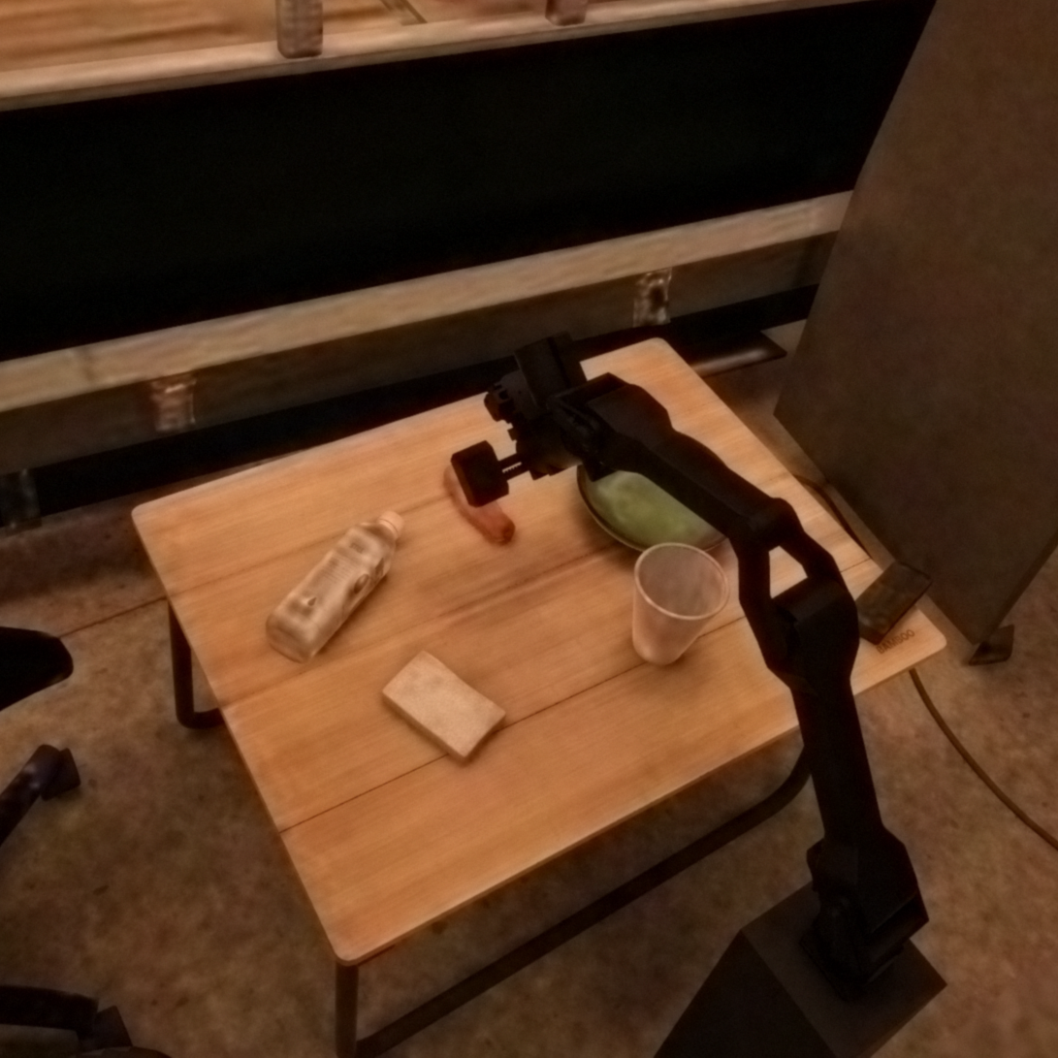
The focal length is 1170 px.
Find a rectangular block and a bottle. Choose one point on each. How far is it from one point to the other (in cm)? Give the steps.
Rectangular block: pixel (453, 707), depth ≈ 121.9 cm
Bottle: pixel (315, 593), depth ≈ 124.9 cm
Gap across the image ≈ 18.6 cm
Depth gap = 124.9 - 121.9 = 3.0 cm
Distance = √(gap across the image² + depth gap²) = √(18.6² + 3.0²) = 18.8 cm
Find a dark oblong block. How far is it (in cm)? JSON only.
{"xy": [887, 612], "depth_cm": 137.4}
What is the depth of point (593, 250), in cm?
190.9
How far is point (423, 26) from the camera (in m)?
1.649
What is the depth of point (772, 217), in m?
2.050
